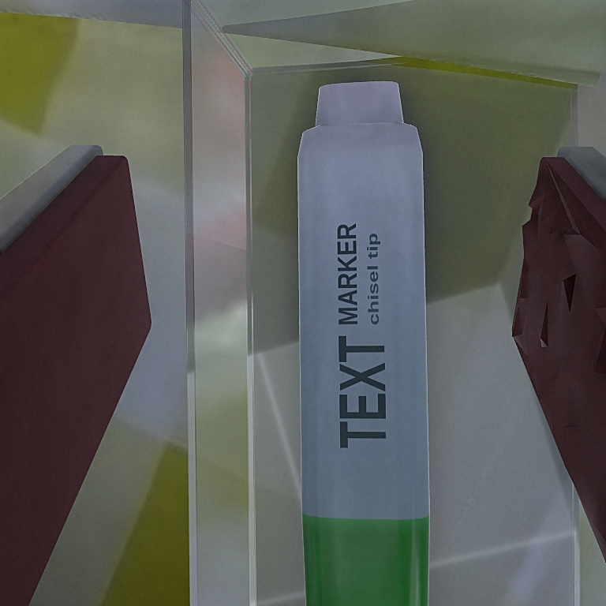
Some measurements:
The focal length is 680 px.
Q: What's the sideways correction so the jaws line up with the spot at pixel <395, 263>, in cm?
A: Right by 1.3 cm
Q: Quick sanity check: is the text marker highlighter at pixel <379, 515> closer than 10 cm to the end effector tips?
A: Yes
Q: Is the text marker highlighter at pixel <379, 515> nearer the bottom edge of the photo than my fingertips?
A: Yes
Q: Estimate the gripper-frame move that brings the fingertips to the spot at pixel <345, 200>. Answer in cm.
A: Right by 0.3 cm, down by 1.7 cm, forward by 5.6 cm
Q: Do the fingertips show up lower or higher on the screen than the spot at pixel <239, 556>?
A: Higher
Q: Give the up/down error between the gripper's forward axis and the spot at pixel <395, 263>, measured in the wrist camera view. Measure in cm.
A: Down by 2.7 cm
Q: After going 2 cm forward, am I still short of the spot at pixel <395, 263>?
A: Yes
